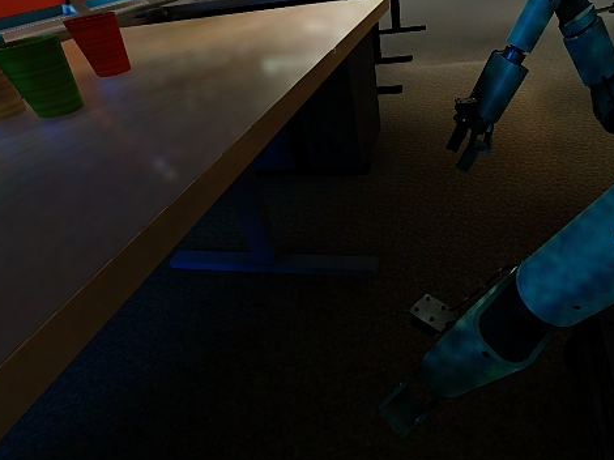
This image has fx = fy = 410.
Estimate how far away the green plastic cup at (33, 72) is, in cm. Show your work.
Real size ~ 10.6 cm
Edge pixels: (20, 39), (51, 118)
Apparent size = sqrt((51 - 20)**2 + (118 - 39)**2) = 85 px
Depth = focal length * real size / apparent size = 410 * 10.6 / 85 = 51.1 cm
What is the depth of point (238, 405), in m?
1.027
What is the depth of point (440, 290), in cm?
125.0
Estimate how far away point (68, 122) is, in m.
0.500
